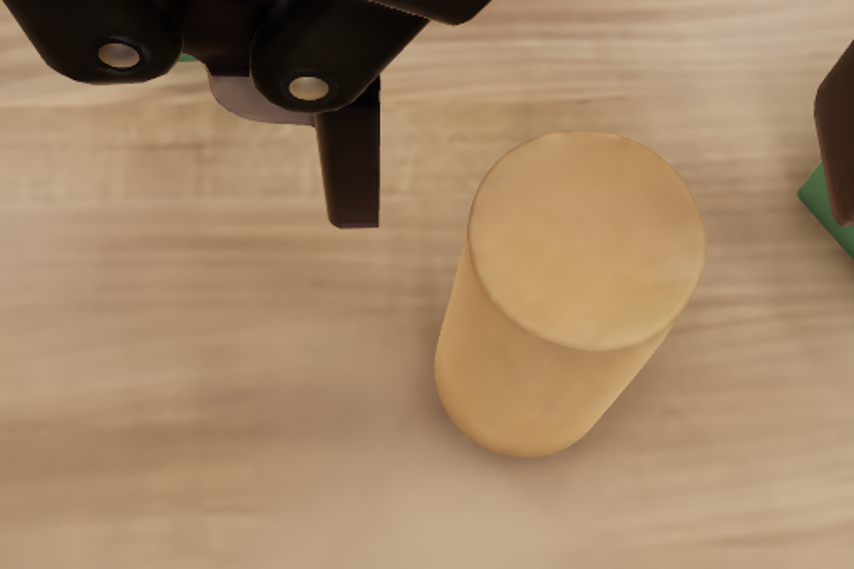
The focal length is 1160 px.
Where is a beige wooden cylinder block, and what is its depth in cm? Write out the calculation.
Location: (600, 238)
Endpoints: (457, 269), (674, 322)
Size in the image = sqrt((674 - 457)**2 + (322 - 269)**2) = 223 px
Actual size ~ 3.7 cm
Distance from the camera = focal length * actual size / size in the image = 1160 * 3.7 / 223 = 19.2 cm
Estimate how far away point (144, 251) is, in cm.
26.5
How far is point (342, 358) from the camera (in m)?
0.255
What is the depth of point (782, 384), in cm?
25.3
